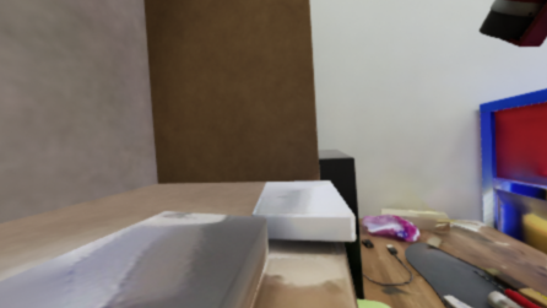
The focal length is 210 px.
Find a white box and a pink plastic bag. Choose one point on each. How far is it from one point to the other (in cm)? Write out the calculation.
White box: pixel (293, 207), depth: about 6.5 cm
Pink plastic bag: pixel (395, 227), depth: about 53.9 cm
Gap across the image: about 35.1 cm
Depth gap = 53.9 - 6.5 = 47.4 cm
Distance = sqrt(gap across the image^2 + depth gap^2) = sqrt(35.1^2 + 47.4^2) = 59.0 cm
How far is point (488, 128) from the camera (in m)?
0.611
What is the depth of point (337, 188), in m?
0.329
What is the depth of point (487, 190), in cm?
62.7
